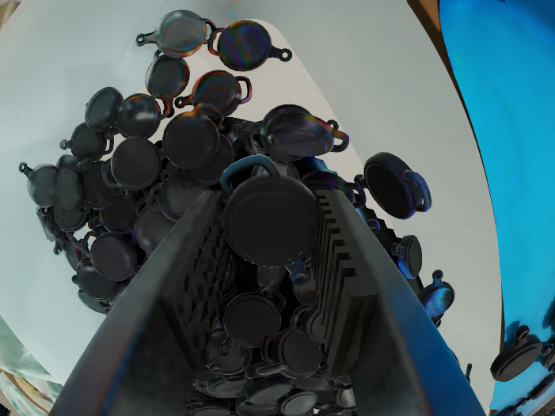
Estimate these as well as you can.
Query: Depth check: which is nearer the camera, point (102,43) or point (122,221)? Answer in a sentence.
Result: Between point (102,43) and point (122,221), the one that comes first in depth is point (102,43).
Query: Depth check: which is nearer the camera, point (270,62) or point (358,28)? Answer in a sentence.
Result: Between point (270,62) and point (358,28), the one that comes first in depth is point (358,28).
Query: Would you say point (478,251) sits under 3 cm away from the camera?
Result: No
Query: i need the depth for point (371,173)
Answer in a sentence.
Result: Point (371,173) lies at roughly 8.6 cm from the camera.
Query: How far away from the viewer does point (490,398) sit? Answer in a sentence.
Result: Point (490,398) appears at a camera distance of 9.0 cm.
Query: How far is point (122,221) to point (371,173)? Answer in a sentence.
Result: In the real scene, point (122,221) and point (371,173) are separated by 12.0 cm, point to point.
